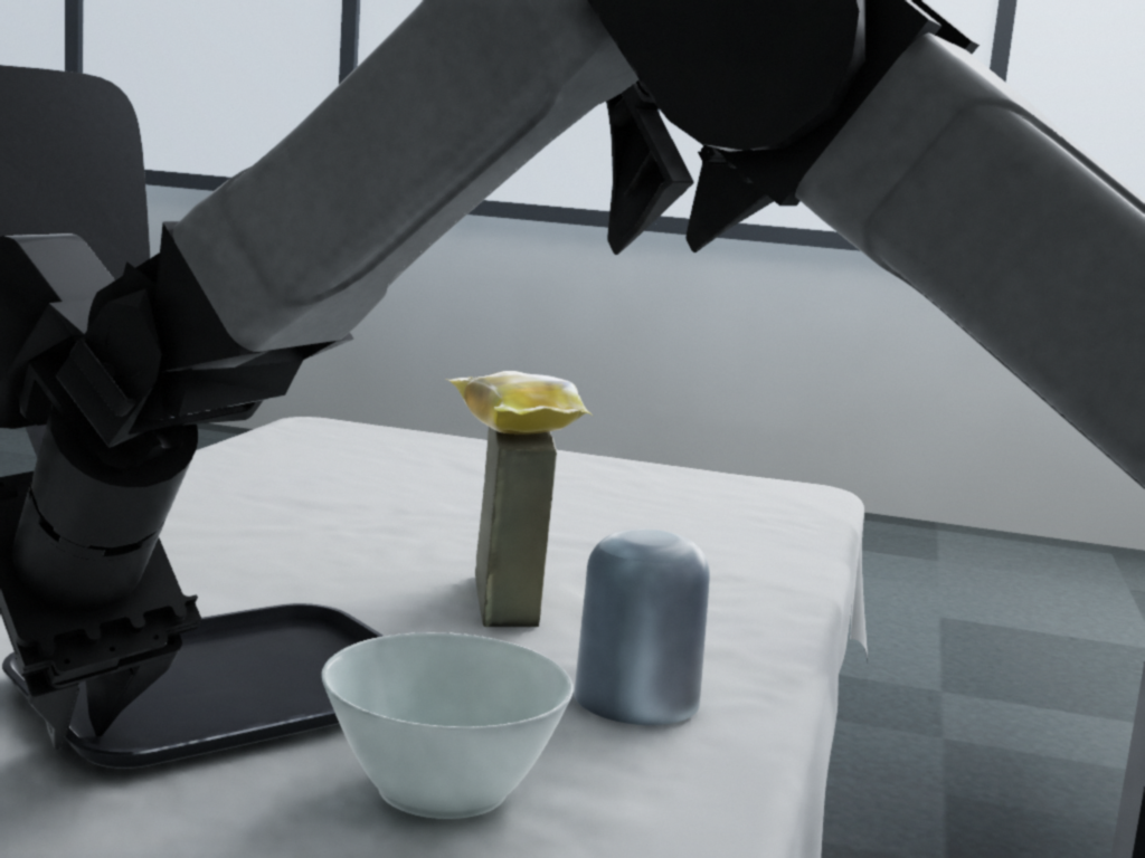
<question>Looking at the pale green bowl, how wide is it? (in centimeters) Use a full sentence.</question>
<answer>A grasp on the pale green bowl requires a jaw opening of about 9.7 centimetres.</answer>
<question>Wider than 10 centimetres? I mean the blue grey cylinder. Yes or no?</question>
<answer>No</answer>
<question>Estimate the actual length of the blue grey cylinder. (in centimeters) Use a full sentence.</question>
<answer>Lengthwise, the blue grey cylinder comes in at around 10.8 centimetres.</answer>
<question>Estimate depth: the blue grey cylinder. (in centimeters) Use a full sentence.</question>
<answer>The camera sees the blue grey cylinder at a depth of 74.4 centimetres.</answer>
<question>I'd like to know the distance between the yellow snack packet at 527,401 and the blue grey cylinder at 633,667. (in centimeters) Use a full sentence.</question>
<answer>Between the yellow snack packet at 527,401 and the blue grey cylinder at 633,667, the distance is 19.5 centimetres.</answer>
